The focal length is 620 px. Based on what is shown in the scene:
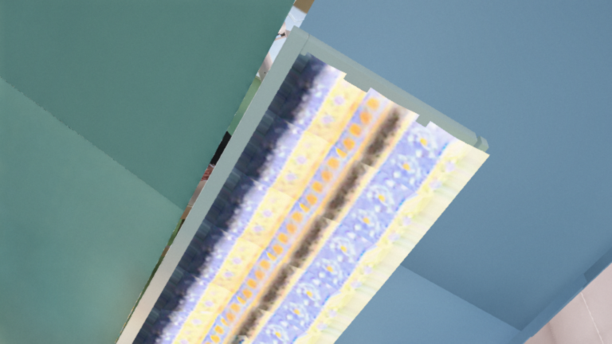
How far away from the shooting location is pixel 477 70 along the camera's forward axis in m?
1.426

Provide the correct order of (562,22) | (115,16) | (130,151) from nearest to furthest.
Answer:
1. (562,22)
2. (115,16)
3. (130,151)

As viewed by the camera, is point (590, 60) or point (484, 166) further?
point (484, 166)

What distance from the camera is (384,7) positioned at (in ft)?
4.537

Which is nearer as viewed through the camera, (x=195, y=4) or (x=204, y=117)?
(x=195, y=4)

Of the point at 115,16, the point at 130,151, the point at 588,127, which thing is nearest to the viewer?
the point at 588,127

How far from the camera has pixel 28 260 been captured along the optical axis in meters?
2.013

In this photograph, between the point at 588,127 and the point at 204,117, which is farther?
the point at 204,117

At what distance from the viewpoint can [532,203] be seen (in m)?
1.572

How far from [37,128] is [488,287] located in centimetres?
136.6

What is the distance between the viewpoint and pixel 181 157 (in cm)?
166.3

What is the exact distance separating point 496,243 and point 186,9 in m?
0.995

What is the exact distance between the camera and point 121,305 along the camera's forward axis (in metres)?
1.932

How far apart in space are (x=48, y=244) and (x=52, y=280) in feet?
0.440

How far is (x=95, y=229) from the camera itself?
186.2 cm

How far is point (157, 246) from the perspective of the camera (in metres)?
1.799

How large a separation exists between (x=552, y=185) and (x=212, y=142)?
867 mm

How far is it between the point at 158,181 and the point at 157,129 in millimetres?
154

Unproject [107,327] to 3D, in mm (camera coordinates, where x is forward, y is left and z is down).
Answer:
(1989, 638, 500)

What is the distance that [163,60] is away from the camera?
158.0 centimetres

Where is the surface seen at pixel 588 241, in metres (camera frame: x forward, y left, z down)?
(1.605, -0.732, 0.181)

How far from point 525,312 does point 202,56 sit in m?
1.125

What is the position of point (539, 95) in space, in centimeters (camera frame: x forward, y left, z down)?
(143.6, -54.0, -17.8)
